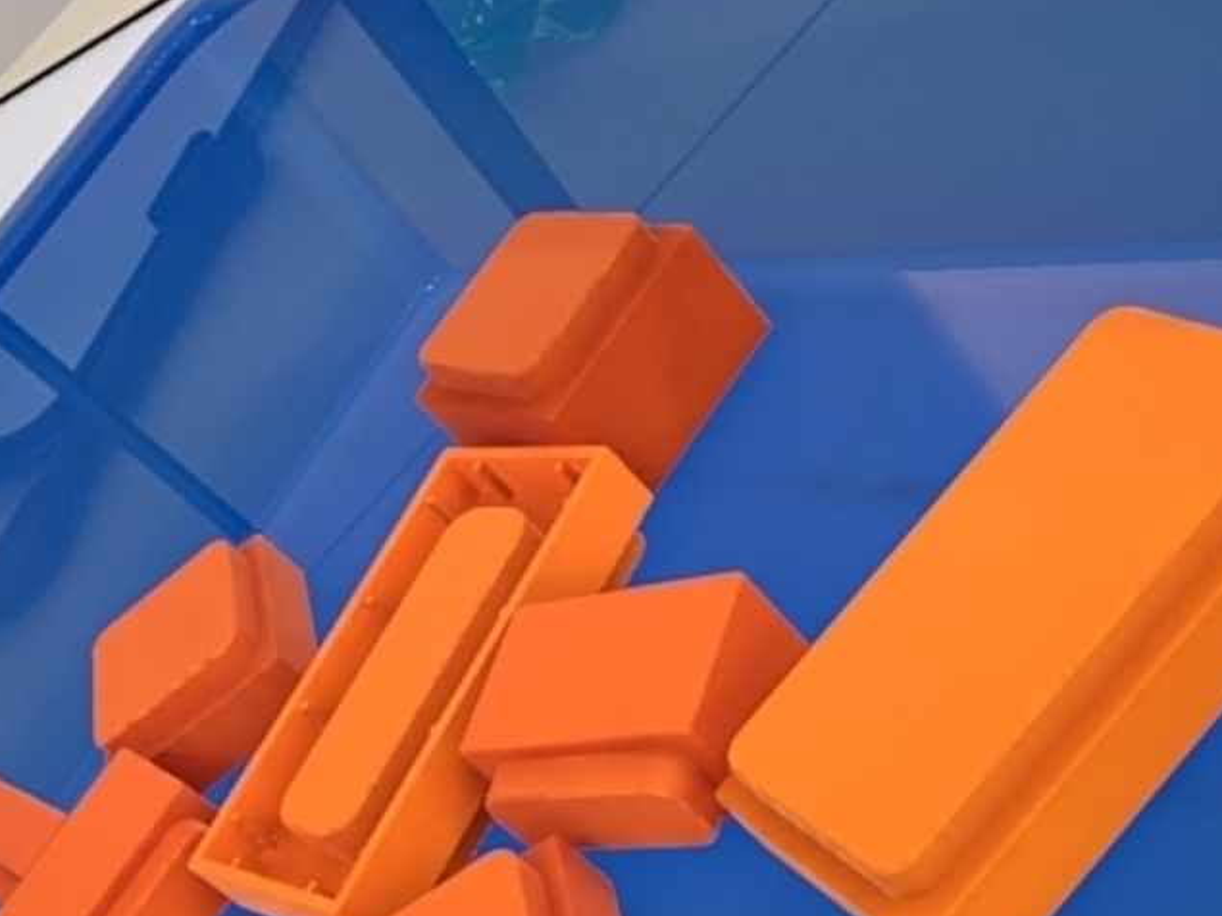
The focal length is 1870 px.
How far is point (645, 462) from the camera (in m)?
0.231
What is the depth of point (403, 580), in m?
0.238
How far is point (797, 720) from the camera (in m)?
0.170
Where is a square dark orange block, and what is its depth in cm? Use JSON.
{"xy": [599, 366], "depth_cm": 22.5}
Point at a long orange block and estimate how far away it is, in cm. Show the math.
Pixel: (1188, 551)
Opposite edges: (941, 496), (1212, 722)
Apparent size = √((1212 - 941)² + (722 - 496)²) = 353 px
True size ≈ 3.2 cm
Distance = focal length × true size / apparent size = 1870 × 3.2 / 353 = 17.0 cm
